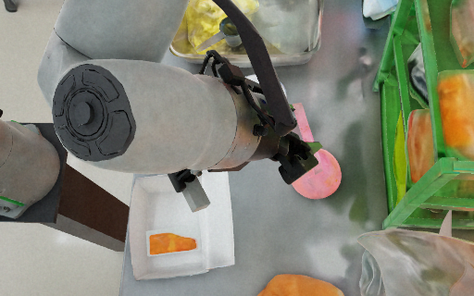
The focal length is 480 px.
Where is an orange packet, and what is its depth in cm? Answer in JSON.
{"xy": [158, 247], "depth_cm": 84.9}
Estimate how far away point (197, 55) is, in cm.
90.7
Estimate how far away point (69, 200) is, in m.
1.088
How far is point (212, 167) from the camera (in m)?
0.435
